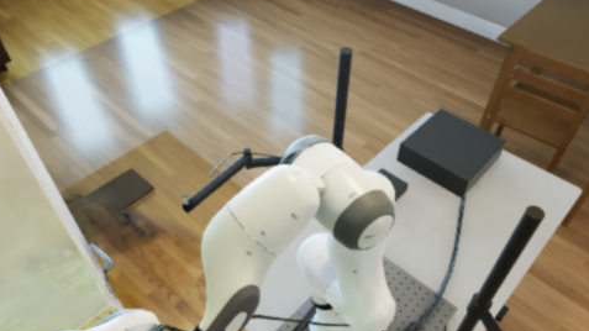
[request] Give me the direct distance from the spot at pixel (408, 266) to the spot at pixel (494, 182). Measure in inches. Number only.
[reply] 20.3
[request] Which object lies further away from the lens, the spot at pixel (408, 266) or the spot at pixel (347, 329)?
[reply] spot at pixel (408, 266)
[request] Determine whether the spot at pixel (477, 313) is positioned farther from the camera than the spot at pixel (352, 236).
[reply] yep
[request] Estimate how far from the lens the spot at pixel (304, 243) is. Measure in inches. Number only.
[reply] 40.4
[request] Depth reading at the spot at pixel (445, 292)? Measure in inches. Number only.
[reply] 54.6
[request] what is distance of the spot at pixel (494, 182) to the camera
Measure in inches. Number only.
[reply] 67.0
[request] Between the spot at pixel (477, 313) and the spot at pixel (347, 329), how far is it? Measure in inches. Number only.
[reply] 11.6
